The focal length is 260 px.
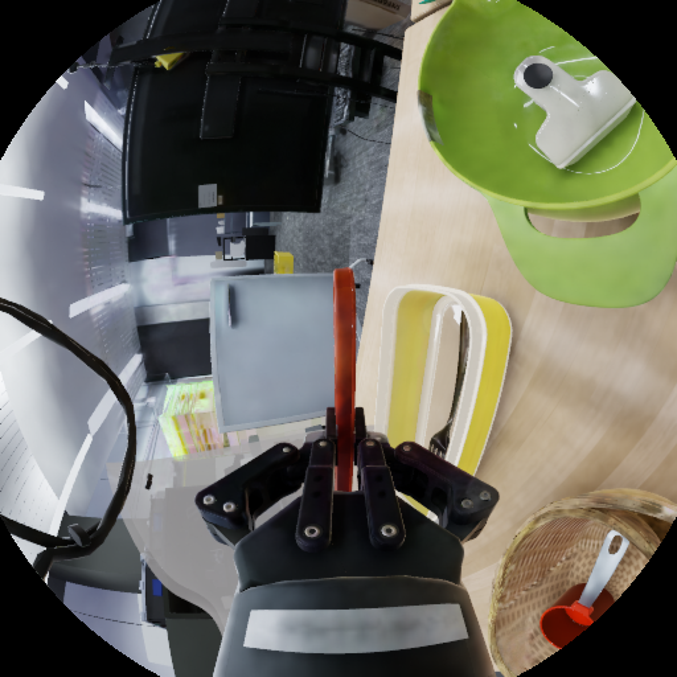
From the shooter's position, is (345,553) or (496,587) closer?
(345,553)

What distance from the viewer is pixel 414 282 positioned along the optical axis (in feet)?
1.007

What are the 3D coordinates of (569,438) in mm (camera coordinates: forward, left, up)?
(135, -175, -76)

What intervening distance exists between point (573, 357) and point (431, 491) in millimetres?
141

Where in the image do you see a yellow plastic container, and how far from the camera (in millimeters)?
[406,360], 278 millimeters

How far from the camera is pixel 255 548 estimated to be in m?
0.068

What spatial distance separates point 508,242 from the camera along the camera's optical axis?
10.5 cm

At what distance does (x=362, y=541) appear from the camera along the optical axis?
7.2 centimetres

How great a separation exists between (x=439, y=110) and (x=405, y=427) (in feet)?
1.072

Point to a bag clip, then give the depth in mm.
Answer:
(567, 150), 91 mm

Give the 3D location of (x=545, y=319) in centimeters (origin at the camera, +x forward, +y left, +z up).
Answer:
(15.7, -15.8, 1.5)

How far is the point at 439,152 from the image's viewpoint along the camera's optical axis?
12.8 cm

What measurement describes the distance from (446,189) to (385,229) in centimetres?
12.7

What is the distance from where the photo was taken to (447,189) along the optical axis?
0.230 metres

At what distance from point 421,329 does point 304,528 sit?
0.774ft

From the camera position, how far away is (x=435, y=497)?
0.352 ft

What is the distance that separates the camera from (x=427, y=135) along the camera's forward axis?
0.433 feet

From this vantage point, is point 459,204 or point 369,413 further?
point 369,413

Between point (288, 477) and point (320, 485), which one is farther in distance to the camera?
point (288, 477)
